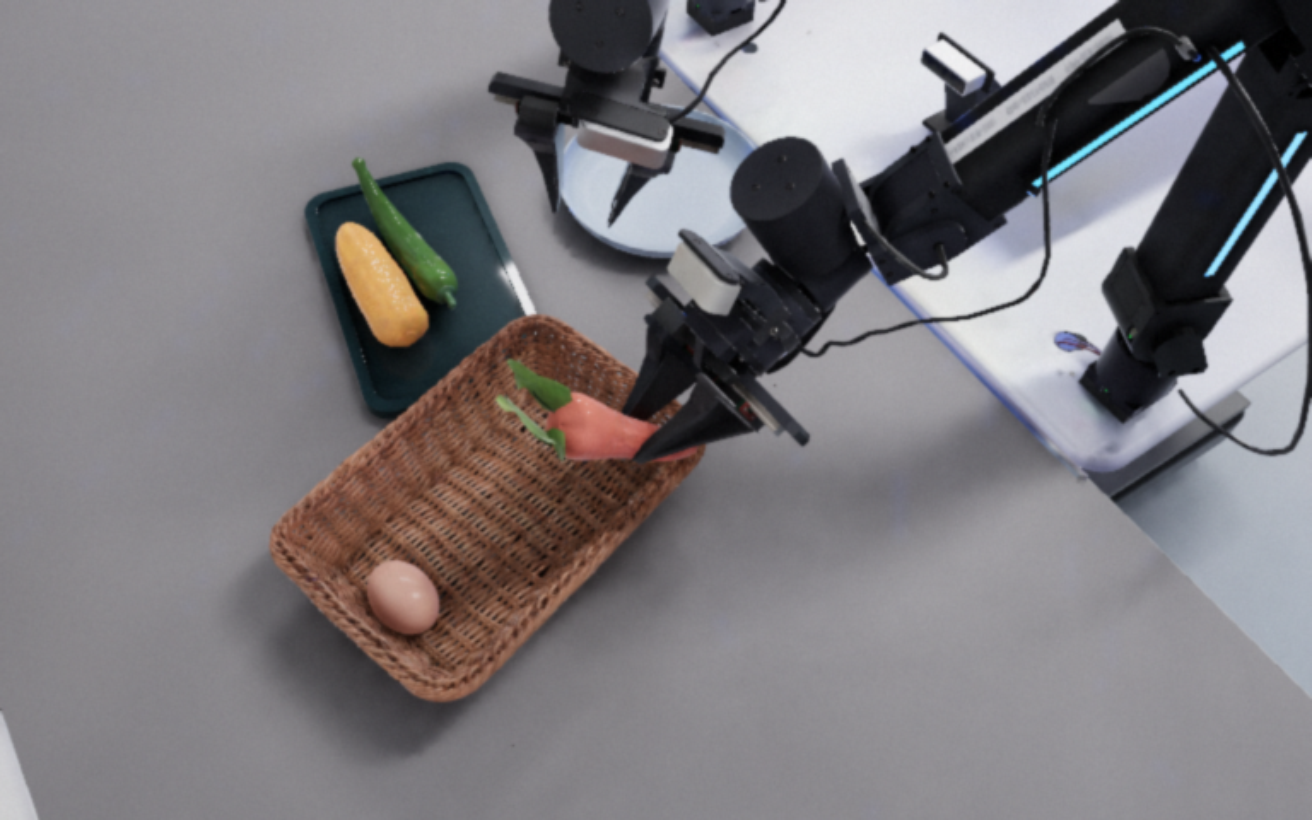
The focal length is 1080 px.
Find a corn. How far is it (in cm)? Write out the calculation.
Pixel: (395, 303)
Edge pixels: (353, 298), (401, 270)
Size in pixels = √((401 - 353)² + (298 - 270)²) = 56 px
Physical size ≈ 4.7 cm
Depth = focal length · physical size / size in pixels = 1080 · 4.7 / 56 = 90.6 cm
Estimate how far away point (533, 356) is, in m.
0.923
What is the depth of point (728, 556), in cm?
83.6
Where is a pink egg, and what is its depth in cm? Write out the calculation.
Pixel: (392, 585)
Edge pixels: (374, 569), (430, 624)
Size in pixels = √((430 - 374)² + (624 - 569)²) = 78 px
Physical size ≈ 5.7 cm
Depth = focal length · physical size / size in pixels = 1080 · 5.7 / 78 = 78.9 cm
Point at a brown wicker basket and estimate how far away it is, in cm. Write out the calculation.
Pixel: (352, 612)
Edge pixels: (347, 635), (620, 362)
Size in pixels = √((620 - 347)² + (635 - 362)²) = 386 px
Physical size ≈ 28.8 cm
Depth = focal length · physical size / size in pixels = 1080 · 28.8 / 386 = 80.6 cm
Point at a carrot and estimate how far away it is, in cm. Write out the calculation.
Pixel: (588, 429)
Edge pixels: (557, 452), (583, 394)
Size in pixels = √((583 - 557)² + (452 - 394)²) = 64 px
Physical size ≈ 4.1 cm
Depth = focal length · physical size / size in pixels = 1080 · 4.1 / 64 = 69.2 cm
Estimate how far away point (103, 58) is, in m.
1.130
